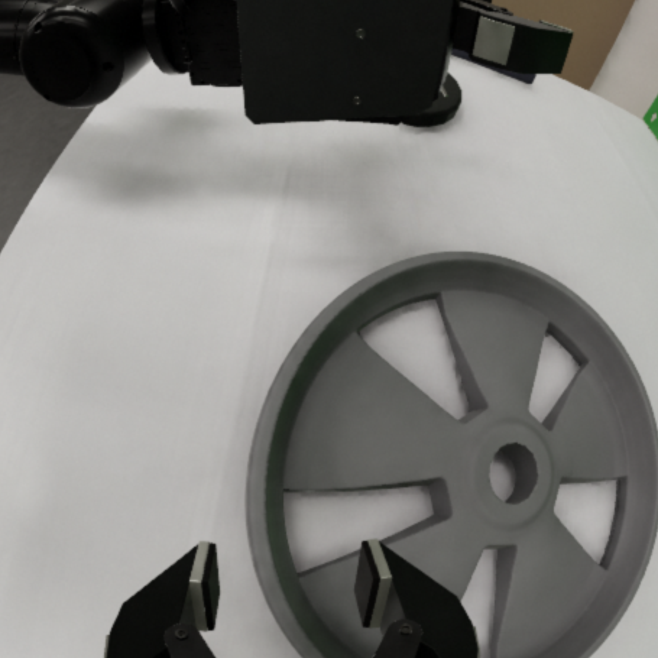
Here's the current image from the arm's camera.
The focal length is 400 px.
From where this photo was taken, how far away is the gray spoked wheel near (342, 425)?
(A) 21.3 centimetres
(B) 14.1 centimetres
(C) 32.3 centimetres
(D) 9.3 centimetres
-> A
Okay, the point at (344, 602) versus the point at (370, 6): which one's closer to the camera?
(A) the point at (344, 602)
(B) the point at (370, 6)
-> B
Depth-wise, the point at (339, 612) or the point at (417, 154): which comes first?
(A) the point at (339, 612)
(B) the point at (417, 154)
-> A
